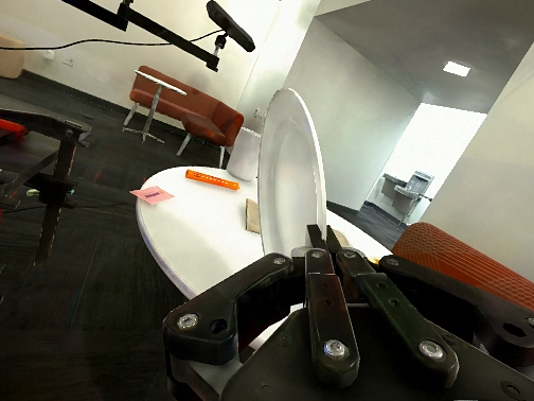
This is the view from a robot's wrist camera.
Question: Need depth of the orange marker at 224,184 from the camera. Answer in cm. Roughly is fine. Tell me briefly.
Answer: Its depth is about 57cm.

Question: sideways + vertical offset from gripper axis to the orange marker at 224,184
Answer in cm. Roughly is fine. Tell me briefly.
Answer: You'd move 13cm left and 6cm down.

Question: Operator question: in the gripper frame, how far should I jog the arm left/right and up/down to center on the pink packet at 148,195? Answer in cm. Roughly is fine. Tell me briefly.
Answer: It's 21cm left and 4cm down.

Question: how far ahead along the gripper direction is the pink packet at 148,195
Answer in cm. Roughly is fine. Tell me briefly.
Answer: 22cm from the fingertips.

